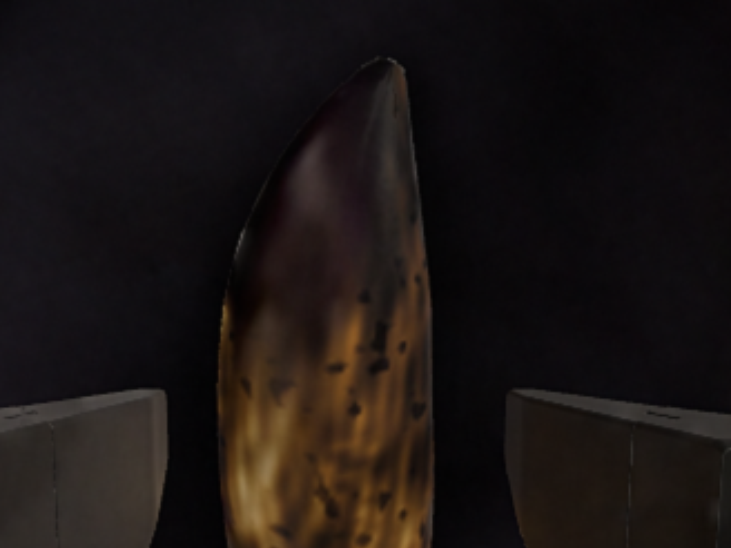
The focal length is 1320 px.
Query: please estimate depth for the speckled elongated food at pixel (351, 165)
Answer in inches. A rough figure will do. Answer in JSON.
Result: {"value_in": 7}
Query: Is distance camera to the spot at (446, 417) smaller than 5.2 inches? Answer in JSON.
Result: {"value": false}
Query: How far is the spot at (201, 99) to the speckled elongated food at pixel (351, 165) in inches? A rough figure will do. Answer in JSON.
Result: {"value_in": 1}
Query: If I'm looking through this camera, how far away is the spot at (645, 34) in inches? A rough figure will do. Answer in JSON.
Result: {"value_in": 8}
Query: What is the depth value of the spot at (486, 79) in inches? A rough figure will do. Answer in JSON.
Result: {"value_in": 8}
